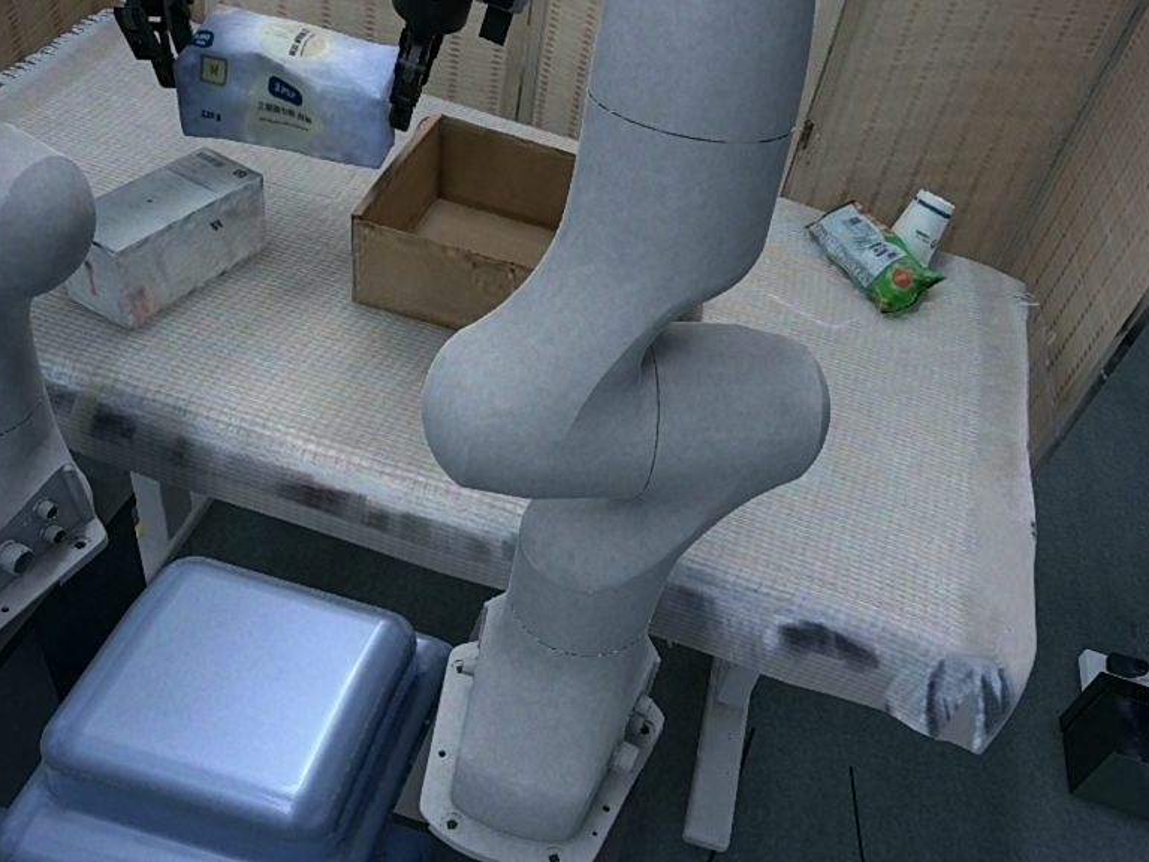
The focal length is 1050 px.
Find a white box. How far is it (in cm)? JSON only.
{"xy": [133, 277], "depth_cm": 107.3}
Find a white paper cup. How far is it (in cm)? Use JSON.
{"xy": [923, 237], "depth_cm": 144.4}
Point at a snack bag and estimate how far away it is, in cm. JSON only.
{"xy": [846, 238], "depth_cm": 143.8}
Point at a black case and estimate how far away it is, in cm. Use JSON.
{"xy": [1137, 775], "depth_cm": 171.7}
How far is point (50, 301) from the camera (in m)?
1.112
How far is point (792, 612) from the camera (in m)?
1.028
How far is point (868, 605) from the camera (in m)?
1.033
